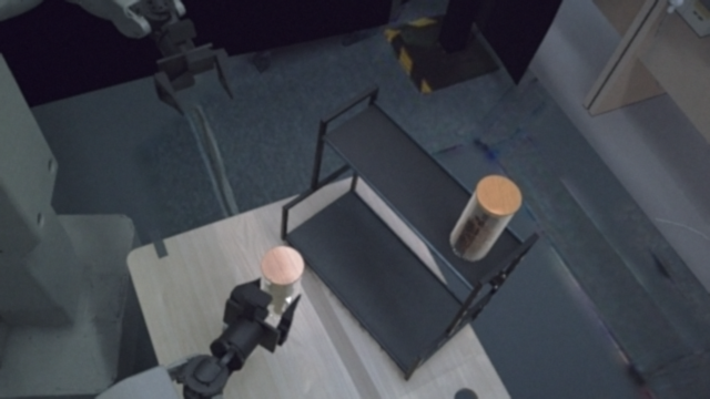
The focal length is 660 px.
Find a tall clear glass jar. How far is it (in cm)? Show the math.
Pixel: (469, 229)
Endpoints: (460, 219), (494, 240)
Apparent size = √((494 − 460)² + (240 − 219)²) = 40 px
Physical size ≈ 6.2 cm
Depth = focal length × physical size ÷ apparent size = 660 × 6.2 ÷ 40 = 102.3 cm
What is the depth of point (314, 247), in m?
1.39
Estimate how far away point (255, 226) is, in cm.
142.3
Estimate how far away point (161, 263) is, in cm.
135.8
